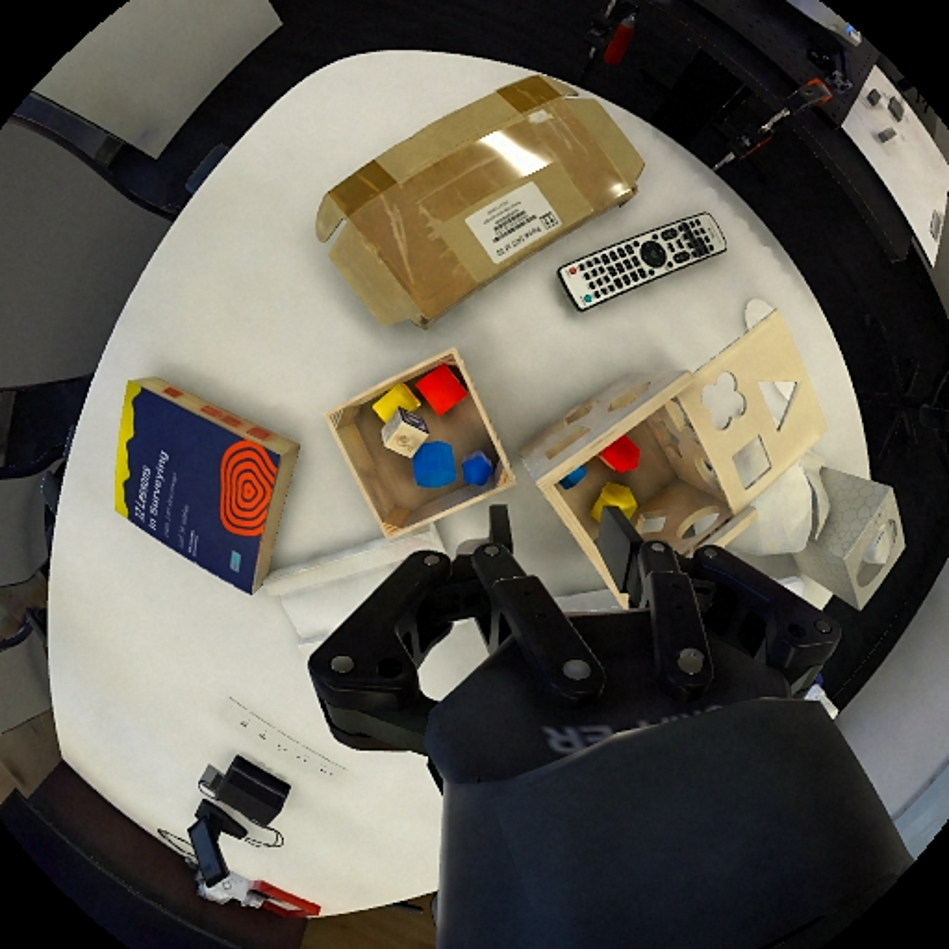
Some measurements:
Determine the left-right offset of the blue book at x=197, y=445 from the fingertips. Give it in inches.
13.1in left or so.

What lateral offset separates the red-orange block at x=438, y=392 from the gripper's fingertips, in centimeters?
About 7.1cm left, I think.

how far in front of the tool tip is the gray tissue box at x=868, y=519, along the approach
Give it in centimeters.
Close to 10.7cm.

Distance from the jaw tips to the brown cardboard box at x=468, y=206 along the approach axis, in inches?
I'd say 8.2in.

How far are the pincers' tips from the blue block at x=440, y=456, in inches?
approx 7.8in

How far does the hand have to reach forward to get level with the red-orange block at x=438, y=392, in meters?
Approximately 0.224m.

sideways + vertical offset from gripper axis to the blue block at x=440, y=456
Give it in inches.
Move the gripper 2.6in left and 1.1in down.

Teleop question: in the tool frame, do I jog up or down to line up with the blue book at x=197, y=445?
Go down.

